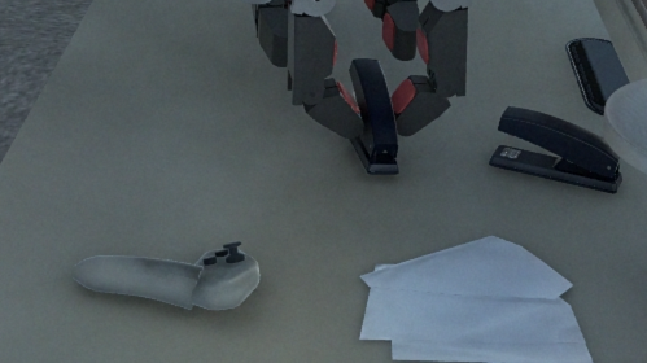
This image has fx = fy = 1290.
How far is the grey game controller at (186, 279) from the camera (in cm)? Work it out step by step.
Real span ≈ 13.3 cm
Edges: (92, 289), (259, 272)
Apparent span = sqrt((259 - 92)^2 + (289 - 272)^2) = 168 px
Depth = focal length * real span / apparent span = 1290 * 13.3 / 168 = 102.1 cm
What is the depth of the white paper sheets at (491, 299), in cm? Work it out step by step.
Real span ≈ 15.2 cm
Edges: (368, 299), (561, 299)
Apparent span = 561 - 368 = 193 px
Depth = focal length * real span / apparent span = 1290 * 15.2 / 193 = 101.6 cm
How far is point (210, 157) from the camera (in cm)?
122.7
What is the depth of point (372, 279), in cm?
104.0
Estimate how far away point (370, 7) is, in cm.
140.7
